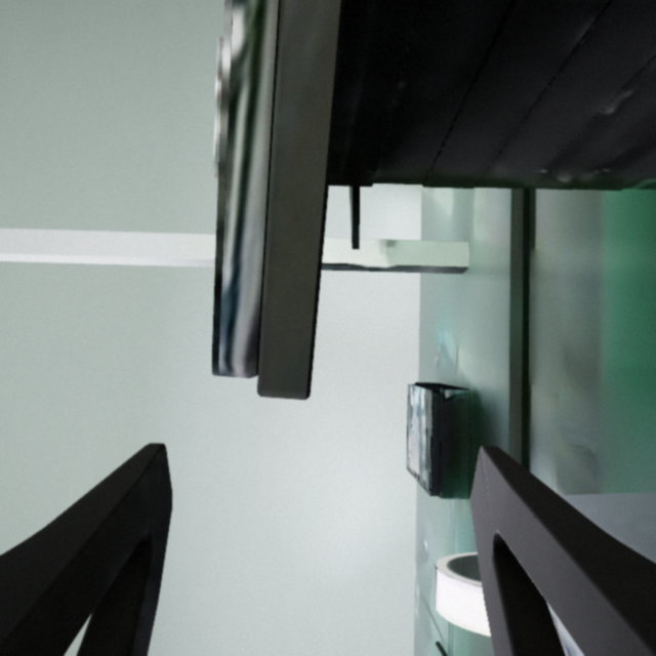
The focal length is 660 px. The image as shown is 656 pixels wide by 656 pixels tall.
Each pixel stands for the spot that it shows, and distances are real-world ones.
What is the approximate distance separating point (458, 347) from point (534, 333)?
34.8 centimetres

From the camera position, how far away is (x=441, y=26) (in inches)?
8.19

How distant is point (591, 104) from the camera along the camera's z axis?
0.251 meters

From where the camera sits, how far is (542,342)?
65.4cm

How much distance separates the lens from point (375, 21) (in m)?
0.205

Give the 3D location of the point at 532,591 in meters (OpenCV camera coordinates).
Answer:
(0.032, 0.041, 0.101)

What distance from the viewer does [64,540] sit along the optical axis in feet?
0.255

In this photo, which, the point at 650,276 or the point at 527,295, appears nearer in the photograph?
the point at 650,276

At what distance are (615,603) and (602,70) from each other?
20.8 cm

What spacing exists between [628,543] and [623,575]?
9.21 inches

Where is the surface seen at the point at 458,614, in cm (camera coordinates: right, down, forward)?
(6.1, 13.4, 30.7)

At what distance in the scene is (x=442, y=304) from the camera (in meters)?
1.164

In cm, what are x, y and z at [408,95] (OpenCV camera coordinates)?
(3.1, -8.9, 25.2)

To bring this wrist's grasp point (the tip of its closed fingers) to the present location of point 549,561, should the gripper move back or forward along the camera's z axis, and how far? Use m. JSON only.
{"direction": "back", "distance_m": 0.035}

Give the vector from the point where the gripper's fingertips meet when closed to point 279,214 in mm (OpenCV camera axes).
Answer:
(-11, -52, 40)

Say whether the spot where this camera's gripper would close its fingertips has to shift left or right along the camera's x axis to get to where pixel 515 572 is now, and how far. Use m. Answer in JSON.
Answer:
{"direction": "right", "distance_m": 0.030}

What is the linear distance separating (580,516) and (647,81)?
200mm

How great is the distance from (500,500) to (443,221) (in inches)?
43.67

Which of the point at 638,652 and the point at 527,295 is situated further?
the point at 527,295

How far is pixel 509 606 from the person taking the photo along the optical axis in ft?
0.328

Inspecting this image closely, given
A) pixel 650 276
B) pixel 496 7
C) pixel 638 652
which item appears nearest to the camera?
pixel 638 652

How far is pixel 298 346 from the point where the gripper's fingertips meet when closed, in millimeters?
55

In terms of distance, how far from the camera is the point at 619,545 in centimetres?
7.8

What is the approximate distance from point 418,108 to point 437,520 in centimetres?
100.6

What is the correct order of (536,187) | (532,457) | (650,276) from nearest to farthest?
(536,187), (650,276), (532,457)

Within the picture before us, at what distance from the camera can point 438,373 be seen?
1185mm

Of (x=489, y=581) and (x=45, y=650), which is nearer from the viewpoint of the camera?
(x=45, y=650)
